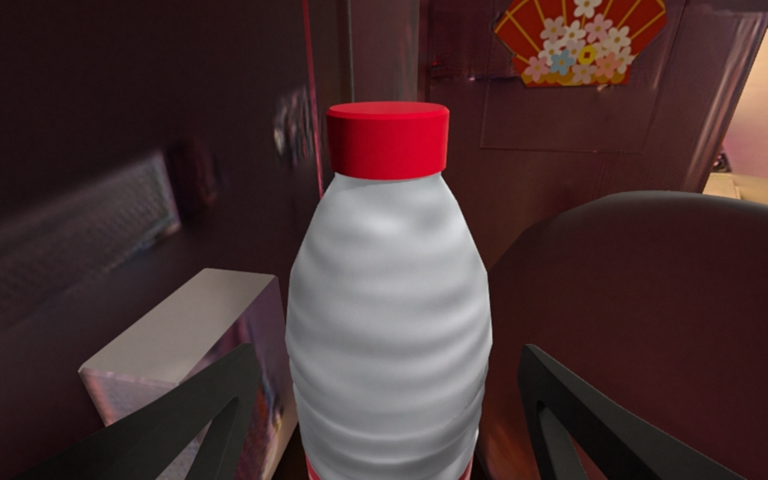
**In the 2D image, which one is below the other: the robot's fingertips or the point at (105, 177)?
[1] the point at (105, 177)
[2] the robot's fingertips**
2

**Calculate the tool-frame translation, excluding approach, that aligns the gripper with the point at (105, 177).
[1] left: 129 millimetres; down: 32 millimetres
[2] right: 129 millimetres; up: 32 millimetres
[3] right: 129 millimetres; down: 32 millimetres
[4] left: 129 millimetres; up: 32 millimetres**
4

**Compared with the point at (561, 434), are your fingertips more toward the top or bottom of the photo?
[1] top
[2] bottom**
1

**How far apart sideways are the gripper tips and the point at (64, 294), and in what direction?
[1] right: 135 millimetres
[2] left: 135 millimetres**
2

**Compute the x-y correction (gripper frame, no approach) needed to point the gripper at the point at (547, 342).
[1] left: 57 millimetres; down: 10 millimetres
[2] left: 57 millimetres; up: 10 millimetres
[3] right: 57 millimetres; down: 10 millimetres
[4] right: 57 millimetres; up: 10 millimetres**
3

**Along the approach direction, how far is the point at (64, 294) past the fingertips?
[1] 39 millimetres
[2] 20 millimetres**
1

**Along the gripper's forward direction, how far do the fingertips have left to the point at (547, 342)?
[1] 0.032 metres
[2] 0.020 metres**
2

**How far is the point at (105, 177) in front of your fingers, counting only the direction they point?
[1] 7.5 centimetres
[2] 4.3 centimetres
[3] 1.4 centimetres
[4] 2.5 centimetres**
1

